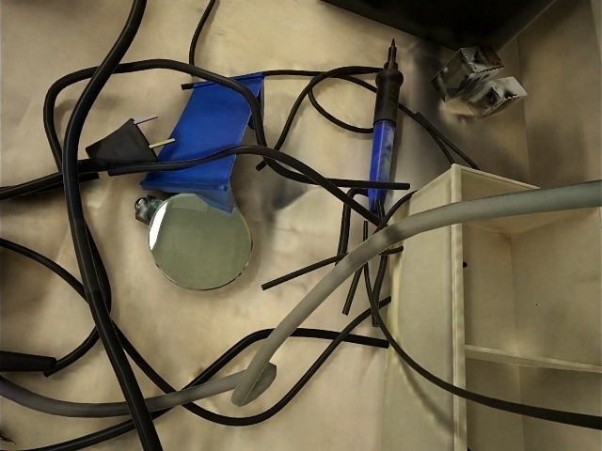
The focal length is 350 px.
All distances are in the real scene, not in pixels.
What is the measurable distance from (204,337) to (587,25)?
38.2 cm

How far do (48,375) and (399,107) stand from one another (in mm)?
297

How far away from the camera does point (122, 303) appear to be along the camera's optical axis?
0.201 meters

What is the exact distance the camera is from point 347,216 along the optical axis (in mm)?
252

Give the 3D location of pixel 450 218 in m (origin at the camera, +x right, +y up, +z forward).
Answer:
(0.045, 0.002, 0.106)

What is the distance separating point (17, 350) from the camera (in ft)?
0.598

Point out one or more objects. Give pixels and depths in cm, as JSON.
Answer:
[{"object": "magnifying lens", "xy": [194, 244], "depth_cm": 21.0}, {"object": "blue soldering iron handle", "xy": [380, 159], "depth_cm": 26.0}]

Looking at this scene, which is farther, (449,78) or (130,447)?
(449,78)

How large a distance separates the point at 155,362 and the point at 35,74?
0.649 feet

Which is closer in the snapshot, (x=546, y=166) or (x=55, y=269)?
(x=55, y=269)

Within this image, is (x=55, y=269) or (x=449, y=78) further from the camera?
(x=449, y=78)

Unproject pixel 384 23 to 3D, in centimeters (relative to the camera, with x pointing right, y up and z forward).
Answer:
(7.6, 18.5, 32.3)

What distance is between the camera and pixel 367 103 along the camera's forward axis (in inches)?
11.47

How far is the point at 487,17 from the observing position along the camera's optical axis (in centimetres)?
29.9

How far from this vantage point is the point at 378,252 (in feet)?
0.406

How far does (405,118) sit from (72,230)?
0.254 m

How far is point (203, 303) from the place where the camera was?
21.3cm

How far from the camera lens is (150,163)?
208mm
